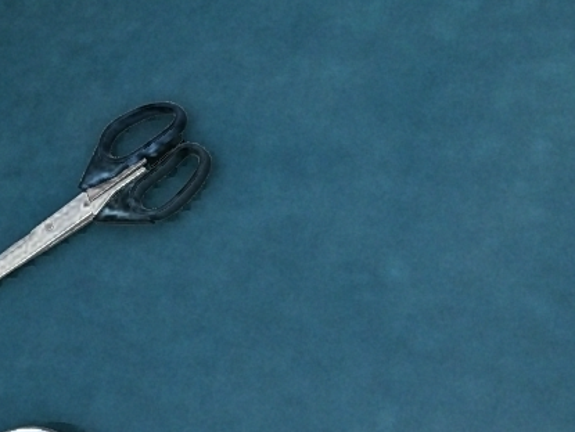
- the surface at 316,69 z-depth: 15.8 inches
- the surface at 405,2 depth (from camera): 15.8 inches
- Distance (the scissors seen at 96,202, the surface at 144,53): 3.6 inches
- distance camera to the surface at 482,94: 14.5 inches
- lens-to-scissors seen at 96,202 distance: 15.9 inches
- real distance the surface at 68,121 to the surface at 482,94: 8.7 inches
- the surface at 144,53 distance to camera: 17.3 inches
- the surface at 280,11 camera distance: 16.6 inches
